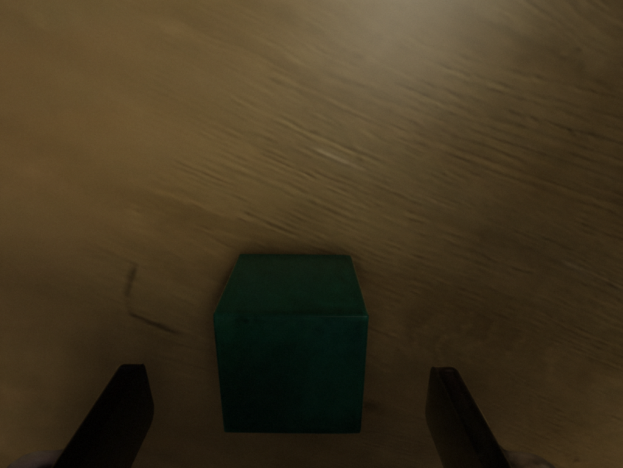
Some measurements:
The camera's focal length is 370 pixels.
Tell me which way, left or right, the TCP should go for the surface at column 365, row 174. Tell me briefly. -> Right for the surface at column 365, row 174.
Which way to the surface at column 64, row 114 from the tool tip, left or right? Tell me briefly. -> Left, I think.
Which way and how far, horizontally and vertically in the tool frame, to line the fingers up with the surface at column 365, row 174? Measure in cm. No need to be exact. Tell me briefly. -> The gripper should go 3 cm right and 5 cm up.
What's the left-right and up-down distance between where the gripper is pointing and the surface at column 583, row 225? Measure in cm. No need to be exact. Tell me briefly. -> 12 cm right and 3 cm up, roughly.
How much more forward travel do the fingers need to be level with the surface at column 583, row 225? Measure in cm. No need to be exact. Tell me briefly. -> The surface at column 583, row 225: 5 cm.
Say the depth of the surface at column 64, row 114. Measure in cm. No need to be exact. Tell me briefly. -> I'd say 14 cm.
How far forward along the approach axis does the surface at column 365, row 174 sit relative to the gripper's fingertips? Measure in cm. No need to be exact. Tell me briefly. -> Looks like 5 cm.
